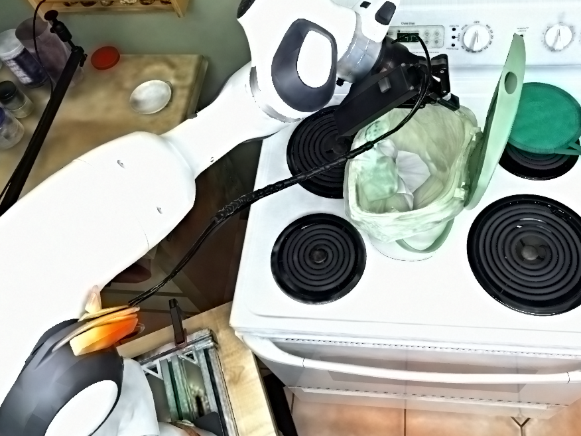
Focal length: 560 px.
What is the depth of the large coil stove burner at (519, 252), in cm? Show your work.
Real size ≈ 18.9 cm
Opposite edges: (481, 260), (580, 242)
Apparent size = √((580 − 481)² + (260 − 242)²) = 101 px
Distance = focal length × real size / apparent size = 560 × 18.9 / 101 = 104.8 cm
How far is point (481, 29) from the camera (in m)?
1.122
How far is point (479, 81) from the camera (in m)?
1.296
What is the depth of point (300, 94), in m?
0.638
